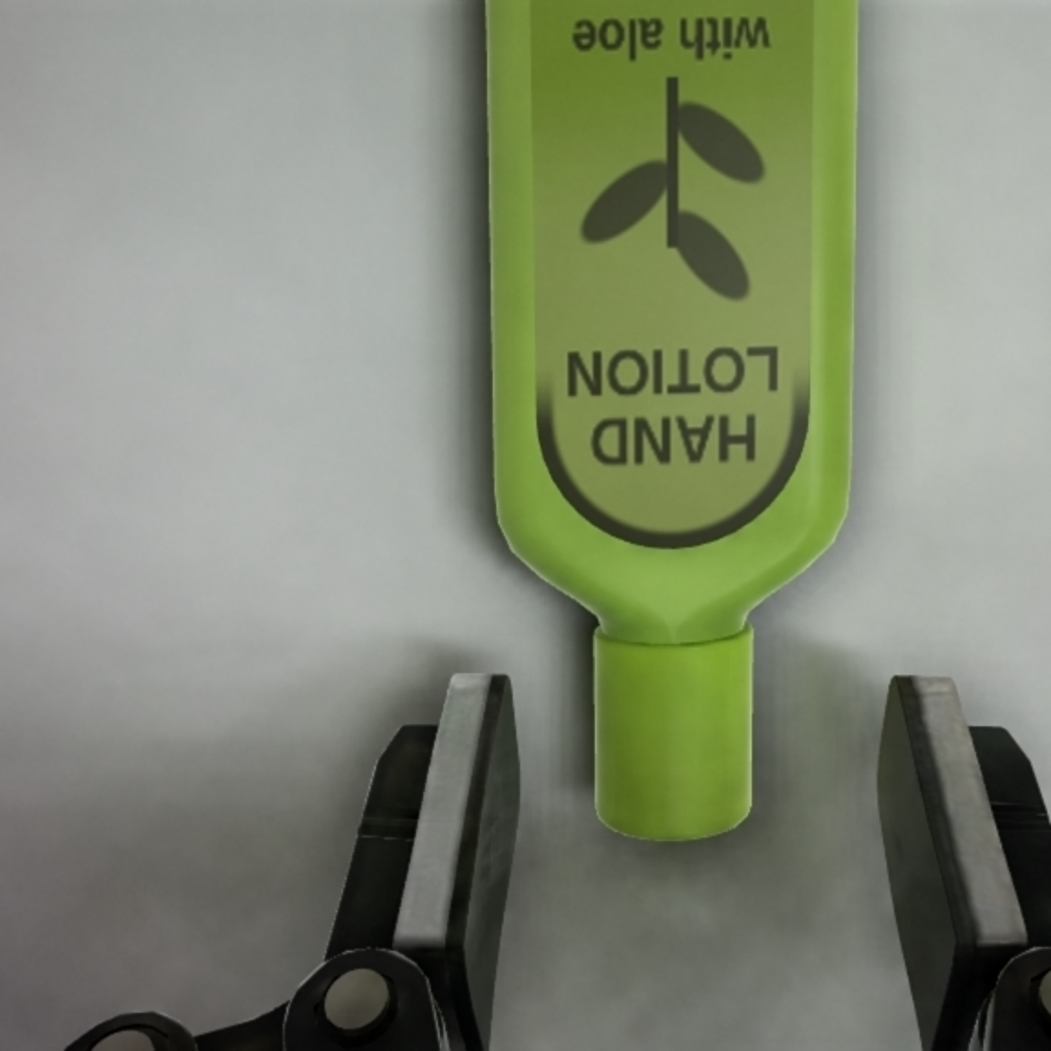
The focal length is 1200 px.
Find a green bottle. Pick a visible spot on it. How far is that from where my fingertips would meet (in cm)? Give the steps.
Where the fingertips would meet: pixel (699, 710), depth ≈ 14.6 cm
Green bottle: pixel (688, 311), depth ≈ 13.3 cm
Ahead = object depth - fingertip depth = 13.3 - 14.6 = -1.3 cm
Right of the fingertips ≈ -0.2 cm
Down from the fingertips ≈ -4.6 cm
Total distance = √(ahead² + right² + down²) = √((-1.3)² + (-0.2)² + (-4.6)²) = 4.8 cm
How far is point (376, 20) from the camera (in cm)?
14.9
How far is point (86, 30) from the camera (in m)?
0.15
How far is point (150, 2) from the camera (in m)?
0.15
